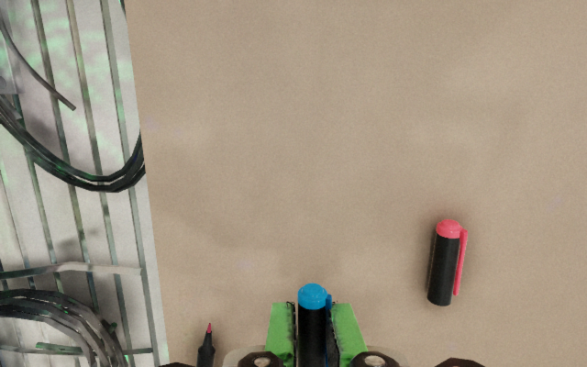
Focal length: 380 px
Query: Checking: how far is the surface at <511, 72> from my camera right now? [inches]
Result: 5.8 inches
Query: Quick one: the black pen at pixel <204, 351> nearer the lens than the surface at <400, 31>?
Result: nope
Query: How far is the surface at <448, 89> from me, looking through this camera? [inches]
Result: 5.9 inches
